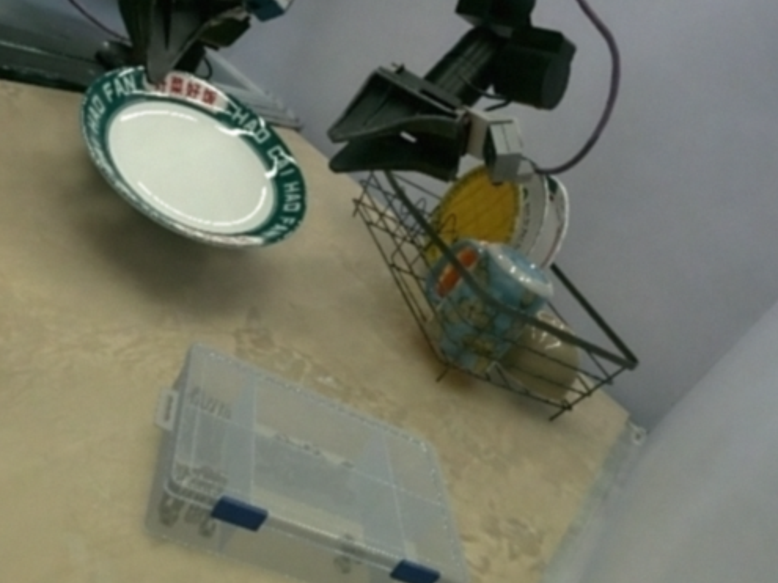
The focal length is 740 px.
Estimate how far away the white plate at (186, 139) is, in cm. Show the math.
True size ~ 19.9 cm
Edges: (89, 88), (298, 227)
Size in the image = sqrt((298 - 89)**2 + (227 - 88)**2) = 251 px
Depth = focal length * true size / size in the image = 740 * 19.9 / 251 = 58.7 cm
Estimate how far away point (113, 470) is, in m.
0.42
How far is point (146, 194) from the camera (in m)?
0.58
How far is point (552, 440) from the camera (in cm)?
82.2
